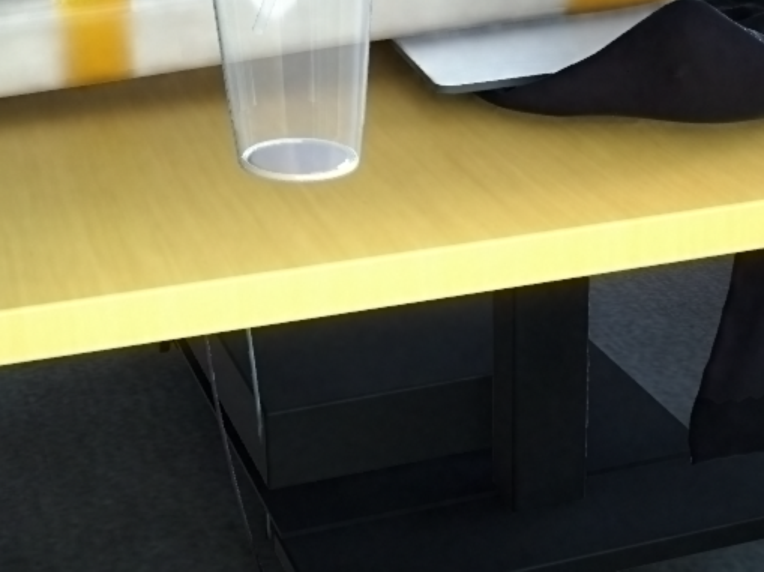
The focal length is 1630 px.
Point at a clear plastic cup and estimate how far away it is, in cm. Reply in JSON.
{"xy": [315, 114], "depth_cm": 79.4}
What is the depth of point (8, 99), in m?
0.962
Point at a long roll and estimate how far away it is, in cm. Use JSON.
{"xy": [45, 15], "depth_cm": 90.1}
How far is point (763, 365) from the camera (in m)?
1.386
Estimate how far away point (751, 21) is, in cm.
104.3
